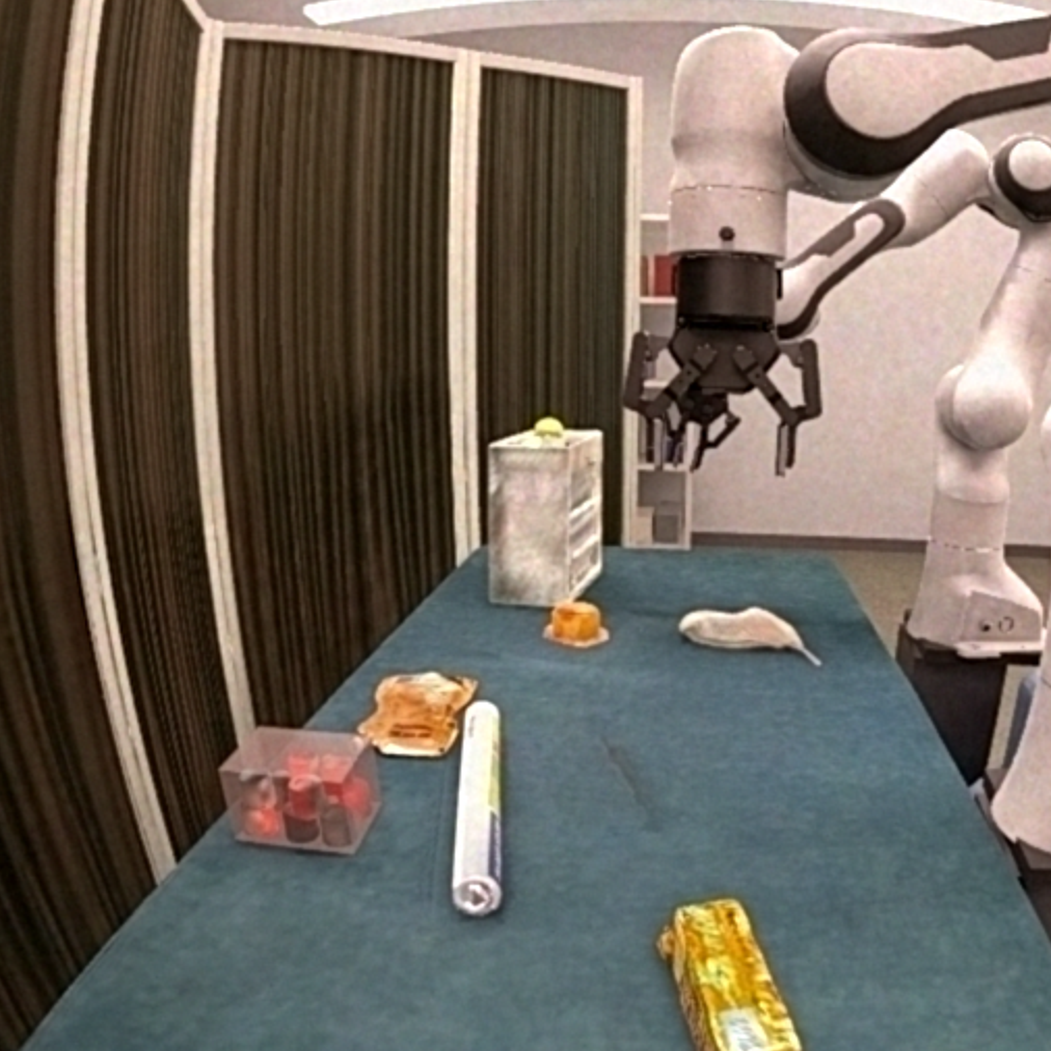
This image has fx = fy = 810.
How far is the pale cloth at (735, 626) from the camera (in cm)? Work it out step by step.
Actual size: about 16.1 cm
Edge pixels: (685, 617), (799, 639)
Size in the image = sqrt((799 - 685)^2 + (639 - 617)^2) = 116 px
Distance = focal length * actual size / size in the image = 810 * 16.1 / 116 = 112.4 cm
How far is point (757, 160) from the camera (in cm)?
50.7
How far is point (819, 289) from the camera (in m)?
0.97
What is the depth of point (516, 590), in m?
1.25
